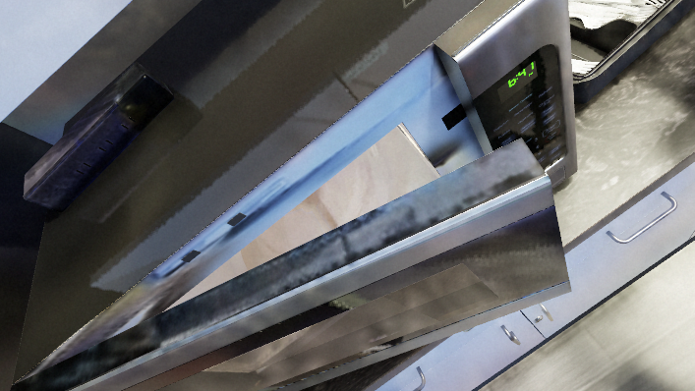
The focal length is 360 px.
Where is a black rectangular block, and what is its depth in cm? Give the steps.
Location: (117, 115)
Edge pixels: (34, 203), (158, 77)
Size in the image = √((158 − 34)² + (203 − 77)²) = 177 px
Actual size ≈ 21.1 cm
Depth = focal length × actual size / size in the image = 360 × 21.1 / 177 = 42.9 cm
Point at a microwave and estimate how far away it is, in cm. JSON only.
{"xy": [116, 340], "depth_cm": 30.3}
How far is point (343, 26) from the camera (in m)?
0.361
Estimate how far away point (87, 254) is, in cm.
38.7
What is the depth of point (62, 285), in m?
0.382
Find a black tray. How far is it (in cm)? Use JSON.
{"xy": [638, 37], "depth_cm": 49.2}
